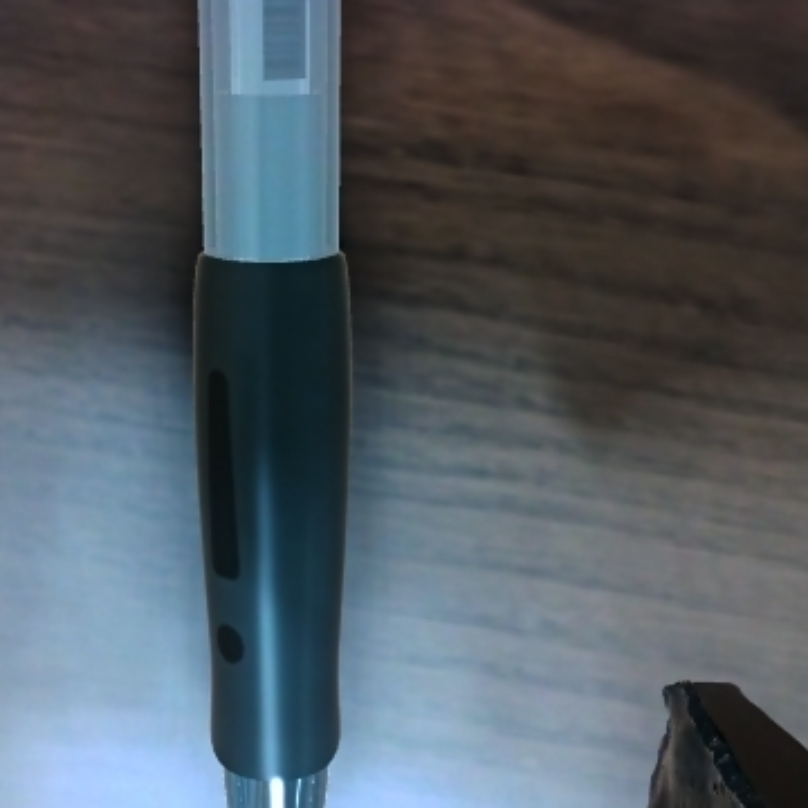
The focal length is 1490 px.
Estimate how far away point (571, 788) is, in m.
0.128
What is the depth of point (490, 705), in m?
0.126
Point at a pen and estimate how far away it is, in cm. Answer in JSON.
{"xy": [265, 120], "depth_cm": 10.2}
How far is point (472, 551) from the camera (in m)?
0.122
